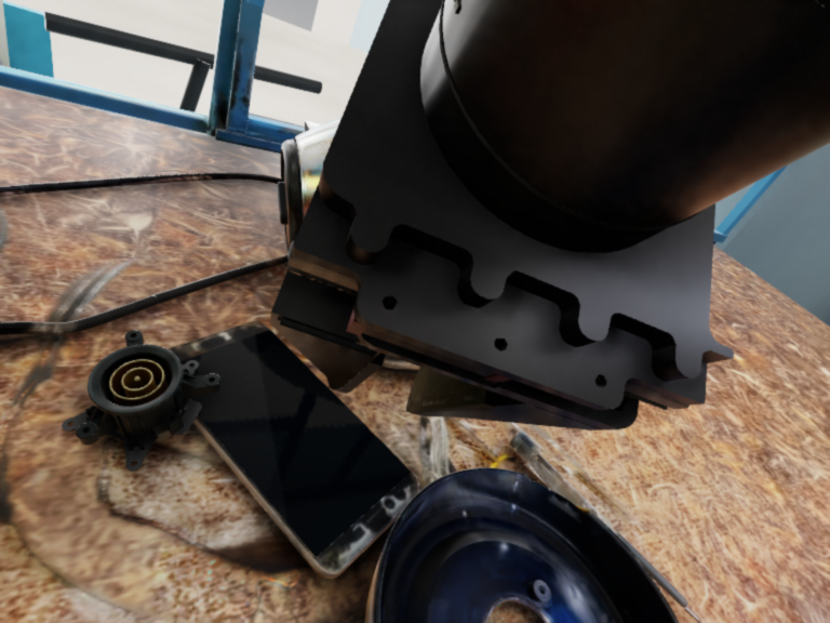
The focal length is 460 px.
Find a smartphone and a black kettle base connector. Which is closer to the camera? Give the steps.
Smartphone: at (271, 448), depth ~ 22.9 cm
Black kettle base connector: at (128, 406), depth ~ 20.4 cm
Compare the depths: 20.4 < 22.9
Closer: black kettle base connector
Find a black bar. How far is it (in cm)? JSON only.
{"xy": [125, 40], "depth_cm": 78.9}
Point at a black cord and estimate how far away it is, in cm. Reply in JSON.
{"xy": [66, 327], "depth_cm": 24.1}
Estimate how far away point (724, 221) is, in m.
1.026
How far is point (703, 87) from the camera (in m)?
0.046
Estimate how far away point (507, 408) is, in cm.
10.9
